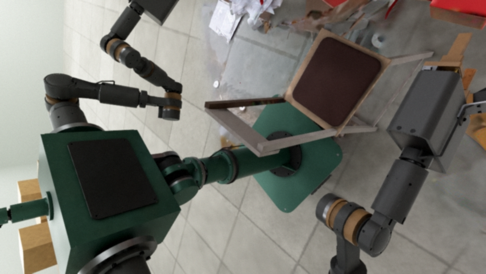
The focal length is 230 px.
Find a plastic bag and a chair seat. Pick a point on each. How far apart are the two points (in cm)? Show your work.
Plastic bag: at (228, 23), depth ≈ 178.7 cm
Chair seat: at (330, 99), depth ≈ 85.3 cm
Gap in the image plane ≈ 84.0 cm
Depth gap = 178.7 - 85.3 = 93.4 cm
Total distance = √(gap in the image plane² + depth gap²) = √(84.0² + 93.4²) = 125.6 cm
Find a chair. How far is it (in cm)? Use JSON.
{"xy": [213, 110], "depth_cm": 73.5}
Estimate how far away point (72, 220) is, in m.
0.475
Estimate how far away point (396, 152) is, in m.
1.139
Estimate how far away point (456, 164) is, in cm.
99.4
